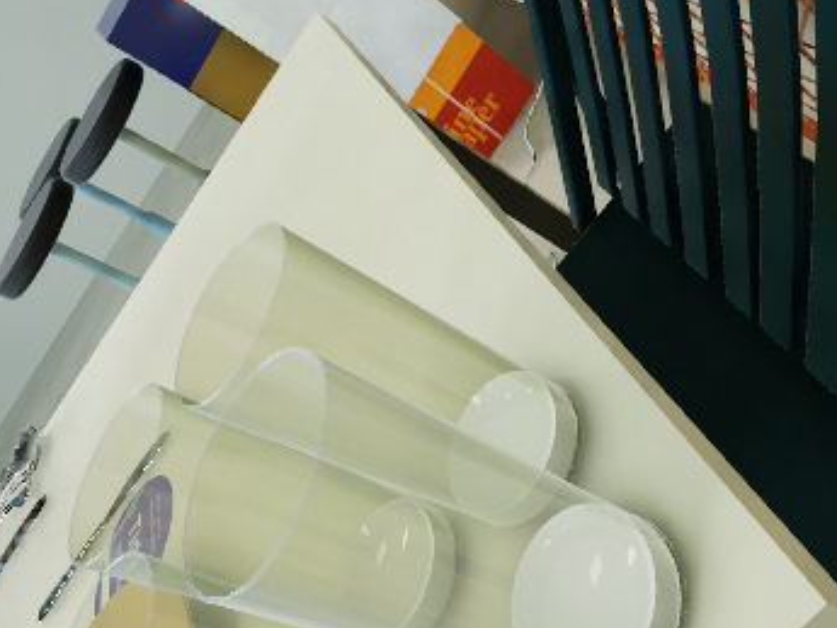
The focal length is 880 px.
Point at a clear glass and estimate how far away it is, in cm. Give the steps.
Position in the image: (593, 602)
Edge pixels: (199, 460), (686, 590)
Size in pixels = sqrt((686 - 199)**2 + (590 - 460)**2) = 504 px
Real size ~ 15.8 cm
Depth = focal length * real size / size in pixels = 880 * 15.8 / 504 = 27.6 cm
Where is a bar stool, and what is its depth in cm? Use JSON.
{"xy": [81, 163], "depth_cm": 205.4}
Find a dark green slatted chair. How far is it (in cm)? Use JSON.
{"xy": [731, 233], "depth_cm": 60.1}
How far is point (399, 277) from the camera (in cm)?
52.8
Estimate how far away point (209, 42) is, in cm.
192.8
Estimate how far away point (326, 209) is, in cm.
66.5
